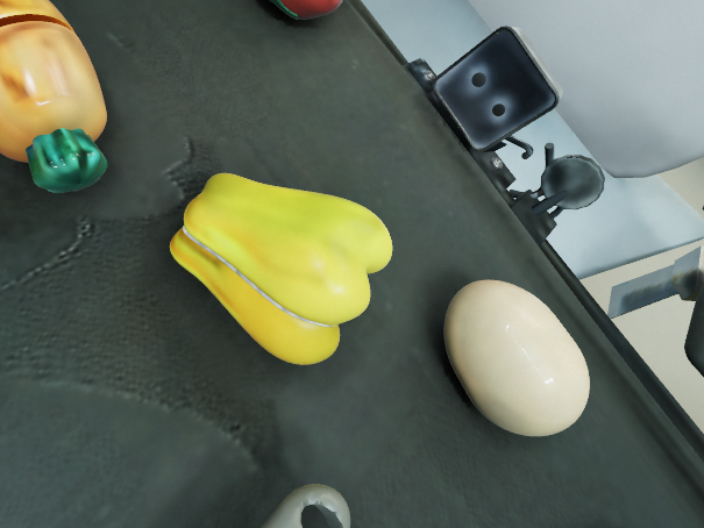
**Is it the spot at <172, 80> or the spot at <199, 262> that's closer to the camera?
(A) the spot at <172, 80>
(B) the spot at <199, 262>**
(B)

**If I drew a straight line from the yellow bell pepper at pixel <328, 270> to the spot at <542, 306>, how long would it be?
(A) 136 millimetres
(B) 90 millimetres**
(B)

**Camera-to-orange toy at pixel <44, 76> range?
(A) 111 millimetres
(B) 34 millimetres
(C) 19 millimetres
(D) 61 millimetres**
(A)

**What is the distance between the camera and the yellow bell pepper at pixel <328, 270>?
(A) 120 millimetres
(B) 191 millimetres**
(A)

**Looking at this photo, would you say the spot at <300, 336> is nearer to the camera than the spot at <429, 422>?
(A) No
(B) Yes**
(B)

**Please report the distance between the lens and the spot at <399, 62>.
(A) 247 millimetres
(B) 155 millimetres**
(A)

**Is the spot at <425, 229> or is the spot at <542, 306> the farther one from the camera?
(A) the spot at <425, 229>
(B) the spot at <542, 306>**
(A)

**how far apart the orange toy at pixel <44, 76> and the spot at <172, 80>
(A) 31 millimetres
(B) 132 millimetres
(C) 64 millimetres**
(C)

